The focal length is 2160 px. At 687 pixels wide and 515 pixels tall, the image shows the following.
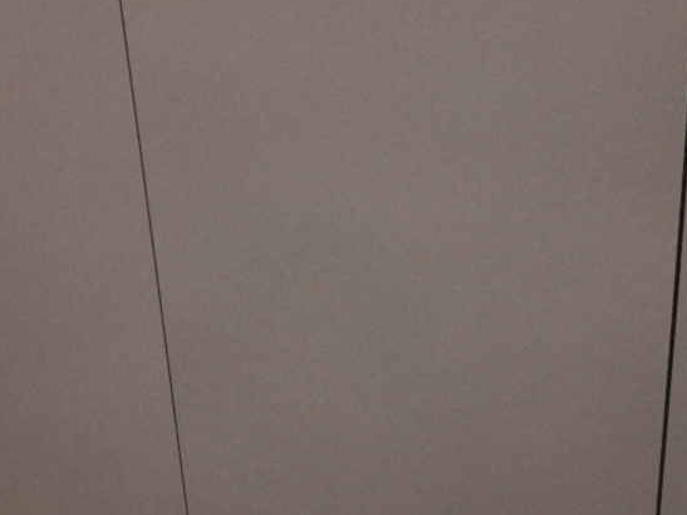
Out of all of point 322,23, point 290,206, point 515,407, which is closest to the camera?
point 322,23

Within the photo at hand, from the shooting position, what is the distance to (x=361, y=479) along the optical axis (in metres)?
1.819

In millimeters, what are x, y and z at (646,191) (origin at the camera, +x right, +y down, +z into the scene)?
(221, -48, 1573)

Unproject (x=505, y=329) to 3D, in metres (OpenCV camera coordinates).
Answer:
(0.126, 0.056, 1.684)

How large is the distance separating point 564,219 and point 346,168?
16.7cm

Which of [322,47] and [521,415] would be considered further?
[521,415]

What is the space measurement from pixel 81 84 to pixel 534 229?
351 millimetres

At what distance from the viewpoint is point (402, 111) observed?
155.4cm

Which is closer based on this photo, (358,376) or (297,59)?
(297,59)

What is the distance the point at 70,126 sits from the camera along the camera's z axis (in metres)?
1.600

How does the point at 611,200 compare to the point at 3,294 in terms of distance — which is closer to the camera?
the point at 611,200

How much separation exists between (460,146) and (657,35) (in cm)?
17.4

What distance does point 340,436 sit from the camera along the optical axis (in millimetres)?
1788

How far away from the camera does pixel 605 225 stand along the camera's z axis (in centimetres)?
160.0

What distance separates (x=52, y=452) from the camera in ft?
6.007

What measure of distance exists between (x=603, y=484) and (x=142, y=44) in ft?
1.799

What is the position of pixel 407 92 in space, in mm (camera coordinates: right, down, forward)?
(46, -118, 1542)

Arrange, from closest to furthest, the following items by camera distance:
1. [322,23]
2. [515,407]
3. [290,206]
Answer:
[322,23], [290,206], [515,407]

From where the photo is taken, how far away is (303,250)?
165.7 centimetres

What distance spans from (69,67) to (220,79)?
4.31 inches

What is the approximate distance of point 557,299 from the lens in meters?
1.655

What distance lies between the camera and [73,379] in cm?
177.3

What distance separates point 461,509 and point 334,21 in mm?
504
